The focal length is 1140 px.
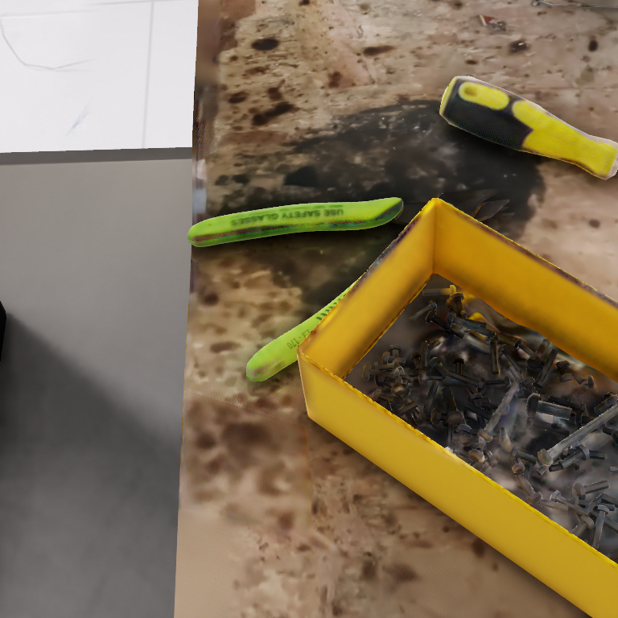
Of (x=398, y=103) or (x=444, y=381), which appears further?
(x=398, y=103)

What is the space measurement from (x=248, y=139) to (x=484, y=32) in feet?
0.45

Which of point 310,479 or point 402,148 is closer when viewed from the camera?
point 310,479

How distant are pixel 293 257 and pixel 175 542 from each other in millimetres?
570

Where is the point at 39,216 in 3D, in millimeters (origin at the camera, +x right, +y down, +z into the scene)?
(-283, -98, 1192)

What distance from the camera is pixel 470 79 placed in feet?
1.71

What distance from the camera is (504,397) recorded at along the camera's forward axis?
1.419 ft

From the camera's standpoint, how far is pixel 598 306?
423mm

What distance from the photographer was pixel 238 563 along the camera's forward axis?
422 millimetres

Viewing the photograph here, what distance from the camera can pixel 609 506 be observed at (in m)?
0.41

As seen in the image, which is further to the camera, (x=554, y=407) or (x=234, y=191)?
(x=234, y=191)

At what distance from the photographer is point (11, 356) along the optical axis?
110.6 centimetres

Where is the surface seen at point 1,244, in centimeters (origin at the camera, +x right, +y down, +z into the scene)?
(-31.8, -6.7, 117.4)

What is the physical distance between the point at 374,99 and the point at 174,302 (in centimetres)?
61.5

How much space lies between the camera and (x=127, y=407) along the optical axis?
3.522 feet

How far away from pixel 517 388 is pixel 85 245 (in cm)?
80.4

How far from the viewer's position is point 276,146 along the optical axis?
1.744ft
